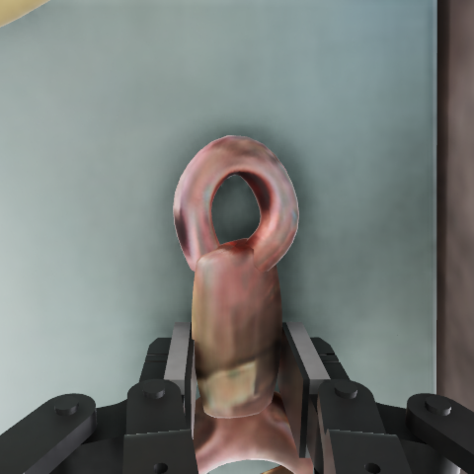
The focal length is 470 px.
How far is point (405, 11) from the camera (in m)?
0.125
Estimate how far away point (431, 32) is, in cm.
12.7
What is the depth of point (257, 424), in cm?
14.2
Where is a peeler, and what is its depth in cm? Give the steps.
Pixel: (251, 295)
Edges: (231, 135), (249, 458)
Apparent size = √((249 - 231)² + (458 - 135)²) = 324 px
True size ≈ 9.6 cm
Depth = focal length × true size / apparent size = 470 × 9.6 / 324 = 13.9 cm
